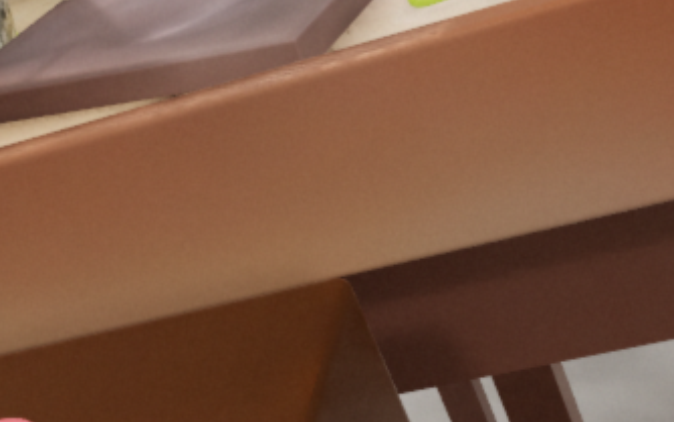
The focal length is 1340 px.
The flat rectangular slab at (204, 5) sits 0.52 meters from the camera.
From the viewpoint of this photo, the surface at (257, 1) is 0.49 meters away.
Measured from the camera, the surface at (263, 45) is 0.45 meters away.
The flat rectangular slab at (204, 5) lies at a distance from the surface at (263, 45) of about 0.08 meters.
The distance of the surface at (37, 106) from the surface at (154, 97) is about 0.06 meters.
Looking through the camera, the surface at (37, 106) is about 0.51 meters away.
